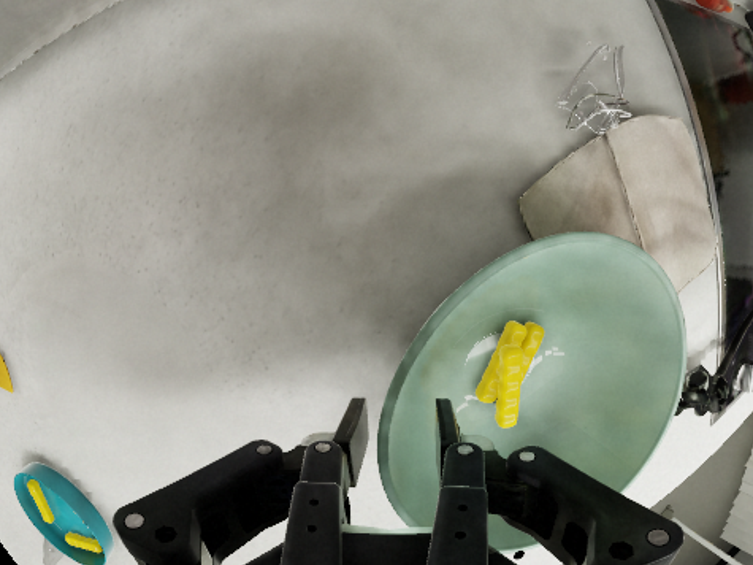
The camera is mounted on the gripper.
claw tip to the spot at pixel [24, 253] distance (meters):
0.29
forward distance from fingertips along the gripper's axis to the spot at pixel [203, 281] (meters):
0.04
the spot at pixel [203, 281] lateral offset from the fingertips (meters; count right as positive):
-0.12
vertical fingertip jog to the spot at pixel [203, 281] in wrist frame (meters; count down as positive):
-0.05
